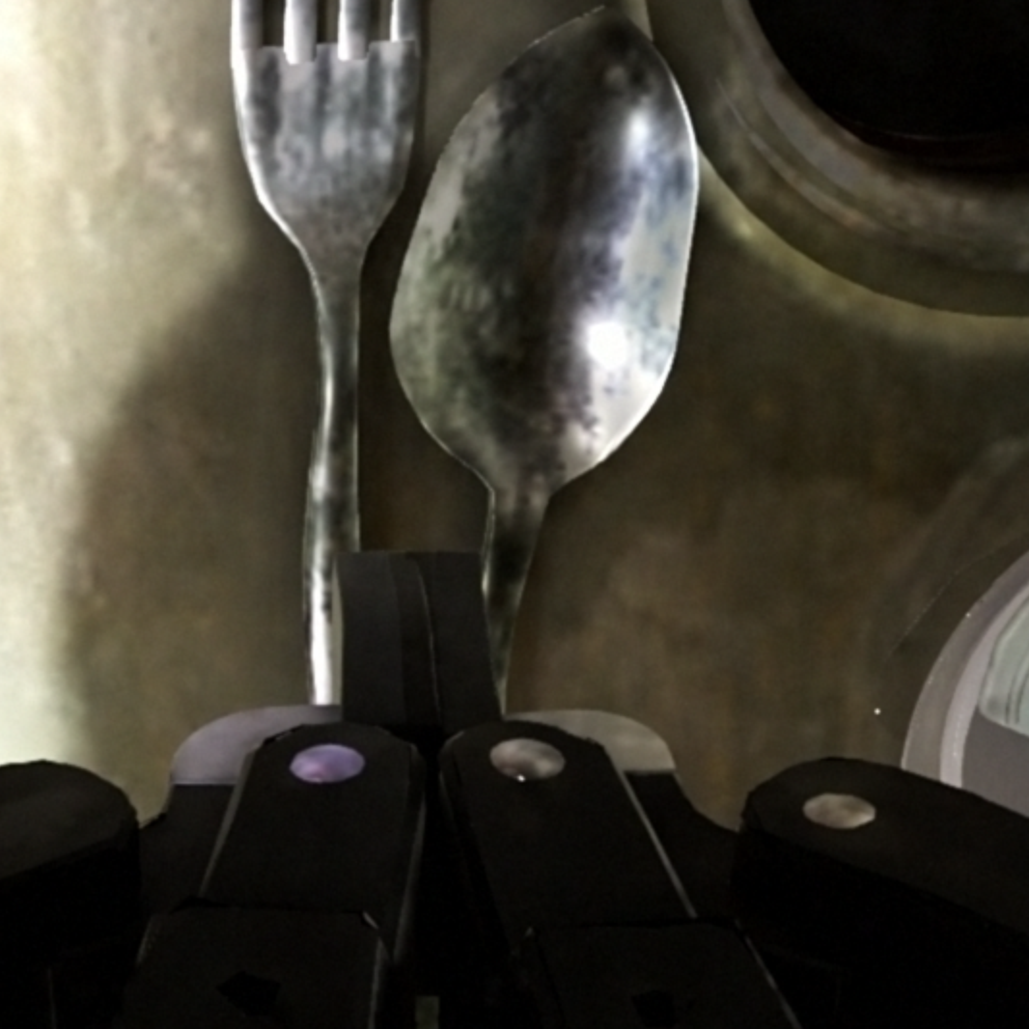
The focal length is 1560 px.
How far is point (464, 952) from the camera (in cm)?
9.1
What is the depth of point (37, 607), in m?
0.215
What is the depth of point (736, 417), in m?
0.211
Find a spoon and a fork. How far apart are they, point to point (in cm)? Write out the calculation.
Spoon: at (568, 292), depth ≈ 20.5 cm
Fork: at (331, 155), depth ≈ 19.7 cm
Difference in the image plane ≈ 3.5 cm
Depth difference = 20.5 - 19.7 = 0.8 cm
Straight-line distance = √(difference in the image plane² + depth difference²) = √(3.5² + 0.8²) = 3.6 cm
